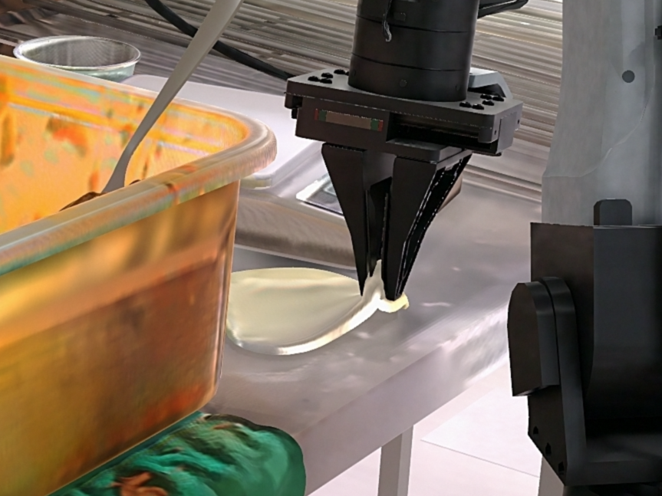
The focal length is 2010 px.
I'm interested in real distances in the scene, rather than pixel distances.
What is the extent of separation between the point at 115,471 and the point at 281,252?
27.8 centimetres

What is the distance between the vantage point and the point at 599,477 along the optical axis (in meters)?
0.658

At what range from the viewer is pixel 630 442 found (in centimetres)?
67.1

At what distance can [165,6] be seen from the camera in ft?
3.317

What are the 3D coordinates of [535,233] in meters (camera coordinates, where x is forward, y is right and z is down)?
(0.704, 0.072, -0.005)

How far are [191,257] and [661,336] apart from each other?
0.247m

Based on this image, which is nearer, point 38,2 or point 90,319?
point 90,319

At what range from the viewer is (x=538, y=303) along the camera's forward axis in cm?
66.4

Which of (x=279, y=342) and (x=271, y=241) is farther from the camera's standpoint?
(x=271, y=241)

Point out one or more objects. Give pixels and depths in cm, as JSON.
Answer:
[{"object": "pale round disc", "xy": [291, 326], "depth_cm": 97.8}, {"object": "grey metal utensil", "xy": [203, 38], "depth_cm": 89.4}]

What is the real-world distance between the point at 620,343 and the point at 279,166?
471 millimetres

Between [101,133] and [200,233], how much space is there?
0.100 m

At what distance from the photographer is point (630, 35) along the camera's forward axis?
0.656 m

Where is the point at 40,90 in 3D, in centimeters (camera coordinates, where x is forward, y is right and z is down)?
(92.7, -13.4, -7.2)

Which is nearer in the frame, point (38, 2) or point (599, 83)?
point (599, 83)

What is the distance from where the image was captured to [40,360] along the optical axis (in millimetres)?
765

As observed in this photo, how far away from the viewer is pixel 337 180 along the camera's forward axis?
94.6 centimetres

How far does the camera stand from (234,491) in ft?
2.696
